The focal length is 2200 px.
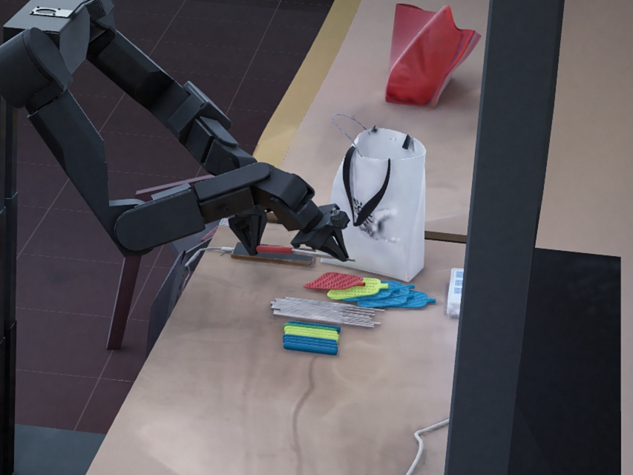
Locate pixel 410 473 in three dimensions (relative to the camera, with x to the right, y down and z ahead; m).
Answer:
(0.157, 0.394, 3.659)

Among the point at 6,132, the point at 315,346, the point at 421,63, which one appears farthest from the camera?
the point at 421,63

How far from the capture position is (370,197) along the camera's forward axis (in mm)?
4446

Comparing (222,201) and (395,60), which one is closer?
(222,201)

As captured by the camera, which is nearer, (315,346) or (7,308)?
(315,346)

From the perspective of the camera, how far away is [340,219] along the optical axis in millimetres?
4126

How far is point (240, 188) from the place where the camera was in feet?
13.685

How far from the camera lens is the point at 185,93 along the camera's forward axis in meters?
4.681

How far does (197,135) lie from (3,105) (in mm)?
448

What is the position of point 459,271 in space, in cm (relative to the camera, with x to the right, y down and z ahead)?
(29.4, 6.9, 450.5)

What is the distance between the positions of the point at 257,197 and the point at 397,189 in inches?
14.66

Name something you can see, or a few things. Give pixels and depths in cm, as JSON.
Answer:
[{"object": "red bag", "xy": [427, 47], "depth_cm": 562.1}, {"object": "white tote bag", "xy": [387, 246], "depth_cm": 449.0}]

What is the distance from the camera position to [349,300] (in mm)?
4379

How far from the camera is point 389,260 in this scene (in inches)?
177.47

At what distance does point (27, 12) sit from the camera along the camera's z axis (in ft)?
14.052

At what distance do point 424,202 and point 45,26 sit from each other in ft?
2.917

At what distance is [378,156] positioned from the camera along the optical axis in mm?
4623

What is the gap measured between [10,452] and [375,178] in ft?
3.250
